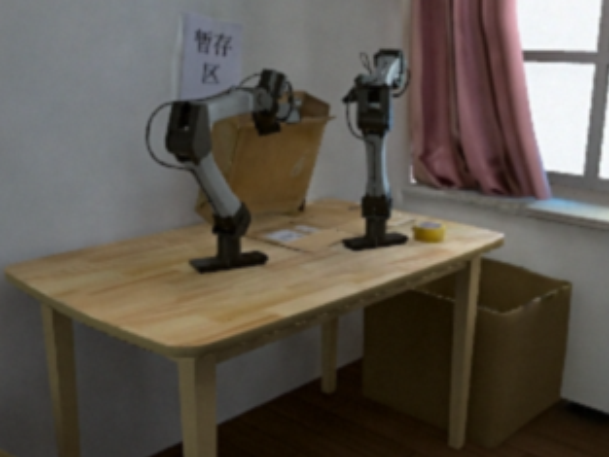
Give the depth of the large brown cardboard box at x=506, y=358 relative to the camera. [m] Tell me briefly. Answer: 2.36 metres.
is point x=452, y=405 further away than 4.4 metres from cam
True or false? Answer: false
Next, the distance between the pink curtain at x=477, y=10 and the large brown cardboard box at x=506, y=358. [m] Answer in a sentence. Answer: I get 1.24 metres.
How far is the pink curtain at x=477, y=10 from where the picture was taken, in m? Answer in a sentence. Answer: The pink curtain at x=477, y=10 sits about 2.57 metres away.
How much distance separates the camera from point x=464, y=236, in m? Tell me briefly. Answer: Roughly 2.25 metres from the viewpoint.
Which one is less deep in the scene, point x=430, y=32 or point x=493, y=442? Answer in a sentence. Answer: Point x=493, y=442 is nearer the lens.
Estimate the distance from the camera to point x=286, y=174. [m] Tell me briefly. Answer: Depth: 2.35 metres.
What is the distance between the camera and point x=520, y=424, in m? Tell me briefly. Answer: Estimated at 2.55 metres.
